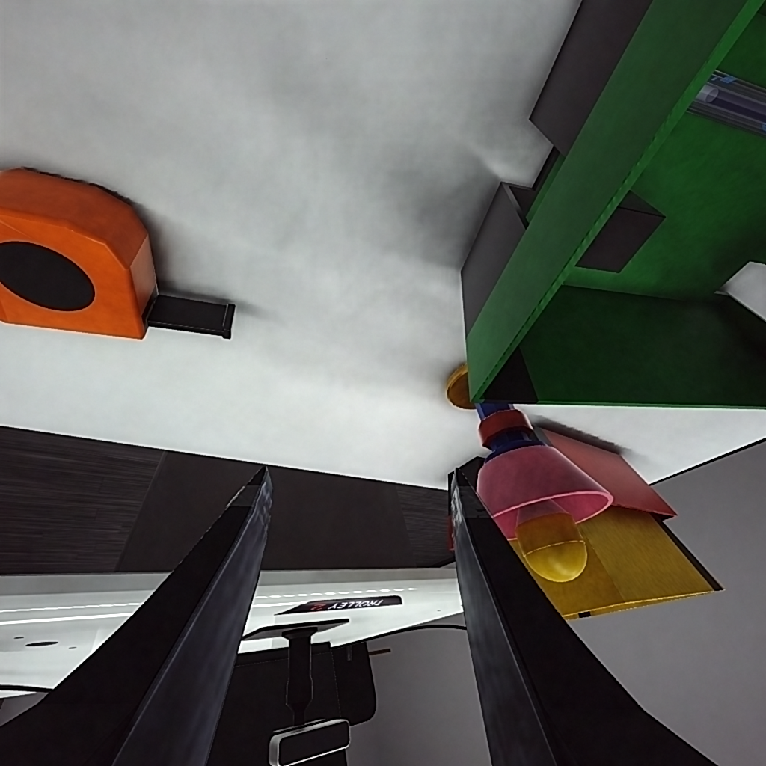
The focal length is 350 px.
What's the lateral misalignment of the tape measure relative to the jaws, in cm? -> Left by 8.3 cm.
Current distance from fingertips to the yellow light bulb, in cm? -> About 10.0 cm.
How much reach is still needed along the approach axis to get level with the tape measure, in cm? -> About 4.3 cm.
Looking at the image, how far left or right of the fingertips is pixel (235, 396), in cm? -> Left by 8.2 cm.
Does aligning the hand with pixel (275, 176) involve moving right? Write 1 for yes and 0 for no. -> 0
